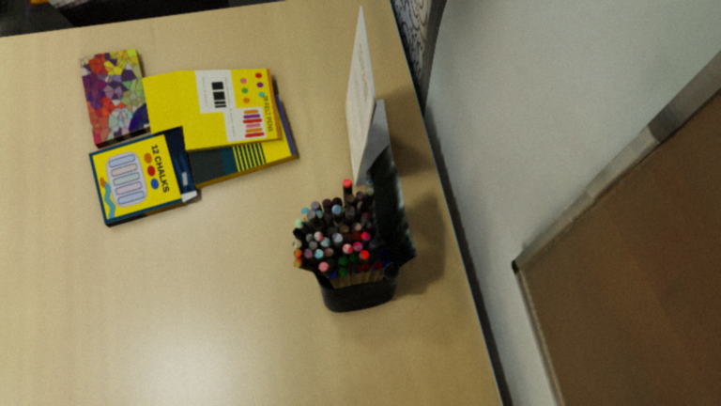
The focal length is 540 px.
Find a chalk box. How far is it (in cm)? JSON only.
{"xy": [143, 173], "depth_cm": 99.0}
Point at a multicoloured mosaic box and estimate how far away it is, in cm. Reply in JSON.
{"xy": [113, 73], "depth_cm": 107.1}
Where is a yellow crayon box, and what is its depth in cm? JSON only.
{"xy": [214, 170], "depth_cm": 99.5}
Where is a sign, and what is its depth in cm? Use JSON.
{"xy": [368, 117], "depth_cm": 81.6}
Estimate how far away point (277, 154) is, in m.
1.011
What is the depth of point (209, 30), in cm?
114.3
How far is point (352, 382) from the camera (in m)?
0.878
